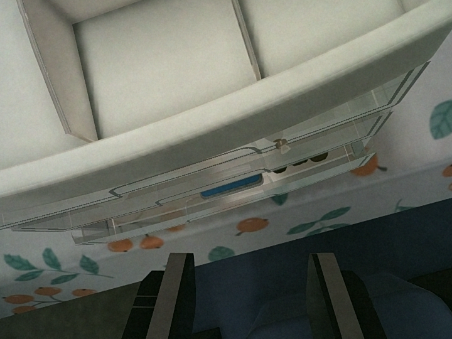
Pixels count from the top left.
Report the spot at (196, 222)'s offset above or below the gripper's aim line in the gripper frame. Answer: The TCP, moving up or down in the gripper's own frame to center on the spot at (196, 222), needs to go 9.7 cm down.
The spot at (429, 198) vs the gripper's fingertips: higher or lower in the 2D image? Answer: In the 2D image, the spot at (429, 198) appears higher than the gripper's fingertips.
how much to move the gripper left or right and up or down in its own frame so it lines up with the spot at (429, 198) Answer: In the end effector's frame, pointing the fingers straight at the spot at (429, 198) calls for a shift of 16.1 cm right and 9.6 cm down.
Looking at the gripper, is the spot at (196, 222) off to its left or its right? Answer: That's left.
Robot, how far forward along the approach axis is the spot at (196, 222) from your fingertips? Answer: Approximately 19.1 cm.
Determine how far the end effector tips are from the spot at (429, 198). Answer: The fingertips are 29.6 cm from the spot at (429, 198).
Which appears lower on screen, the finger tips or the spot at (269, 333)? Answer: In the shot, the spot at (269, 333) appears lower than the finger tips.
